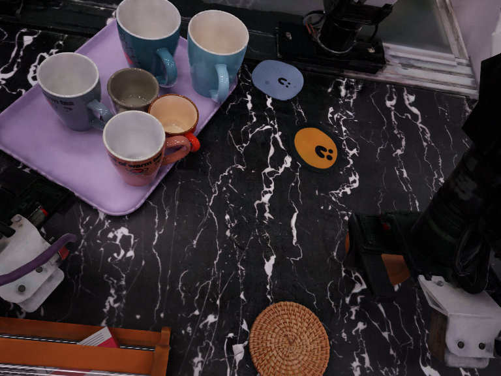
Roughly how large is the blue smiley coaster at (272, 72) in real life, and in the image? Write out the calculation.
Physical size ≈ 8.4 cm
Opposite edges: (255, 68), (300, 90)
Apparent size = √((300 - 255)² + (90 - 68)²) = 50 px
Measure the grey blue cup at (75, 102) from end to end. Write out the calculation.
Physical size ≈ 10.1 cm
Opposite edges: (60, 52), (85, 131)
Apparent size = √((85 - 60)² + (131 - 52)²) = 83 px
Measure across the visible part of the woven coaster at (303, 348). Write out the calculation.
Physical size ≈ 9.8 cm
Opposite edges: (249, 338), (328, 338)
Apparent size = 328 - 249 = 79 px
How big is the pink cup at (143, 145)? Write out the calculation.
Physical size ≈ 7.9 cm
Opposite edges: (119, 113), (160, 167)
Apparent size = √((160 - 119)² + (167 - 113)²) = 68 px
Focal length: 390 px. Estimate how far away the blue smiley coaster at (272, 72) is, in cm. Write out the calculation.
Distance = focal length × physical size / apparent size = 390 × 8.4 / 50 = 65.5 cm
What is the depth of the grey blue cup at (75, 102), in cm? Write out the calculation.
Distance = focal length × physical size / apparent size = 390 × 10.1 / 83 = 47.5 cm
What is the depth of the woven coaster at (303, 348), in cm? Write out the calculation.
Distance = focal length × physical size / apparent size = 390 × 9.8 / 79 = 48.4 cm
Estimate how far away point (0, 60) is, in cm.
55.8
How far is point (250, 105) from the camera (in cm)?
61.5
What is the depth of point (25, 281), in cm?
30.5
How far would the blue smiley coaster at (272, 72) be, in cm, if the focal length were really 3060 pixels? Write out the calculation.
Distance = focal length × physical size / apparent size = 3060 × 8.4 / 50 = 514.1 cm
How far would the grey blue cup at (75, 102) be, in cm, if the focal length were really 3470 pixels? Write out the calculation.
Distance = focal length × physical size / apparent size = 3470 × 10.1 / 83 = 422.3 cm
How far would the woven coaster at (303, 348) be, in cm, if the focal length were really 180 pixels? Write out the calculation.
Distance = focal length × physical size / apparent size = 180 × 9.8 / 79 = 22.3 cm
